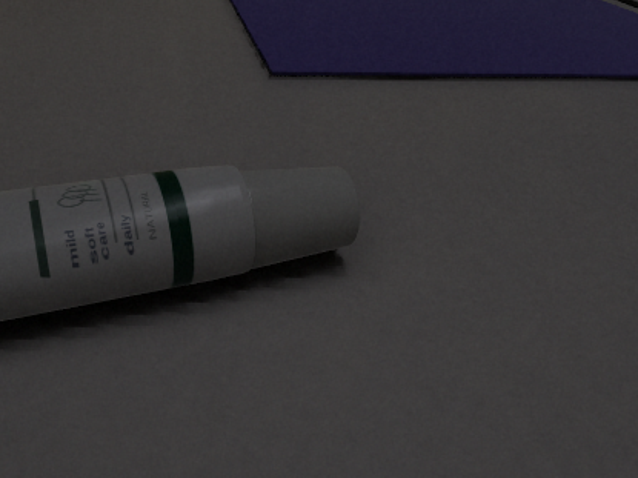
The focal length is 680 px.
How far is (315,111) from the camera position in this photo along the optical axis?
22.6 cm

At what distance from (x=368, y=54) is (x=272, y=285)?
17.5cm

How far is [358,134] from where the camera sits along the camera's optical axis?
0.211m

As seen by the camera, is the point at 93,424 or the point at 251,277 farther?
the point at 251,277

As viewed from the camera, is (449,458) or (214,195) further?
(214,195)

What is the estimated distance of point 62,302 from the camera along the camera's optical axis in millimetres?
115

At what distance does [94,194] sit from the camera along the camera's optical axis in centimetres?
11.8

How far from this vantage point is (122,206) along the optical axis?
0.383ft

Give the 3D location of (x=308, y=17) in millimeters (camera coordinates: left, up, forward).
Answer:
(5, 110, 338)

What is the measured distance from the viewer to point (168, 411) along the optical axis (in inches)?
4.11

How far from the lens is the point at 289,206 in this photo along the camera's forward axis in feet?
0.421

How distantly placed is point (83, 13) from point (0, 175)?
0.592 feet

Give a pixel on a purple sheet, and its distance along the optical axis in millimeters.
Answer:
(291, 23), 323 millimeters

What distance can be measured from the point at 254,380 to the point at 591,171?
13.3cm

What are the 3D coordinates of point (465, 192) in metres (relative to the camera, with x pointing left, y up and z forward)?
(-0.039, 0.012, 0.179)

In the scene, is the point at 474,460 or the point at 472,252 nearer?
the point at 474,460

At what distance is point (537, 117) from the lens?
23.8 centimetres

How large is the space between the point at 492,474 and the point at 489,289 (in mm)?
49
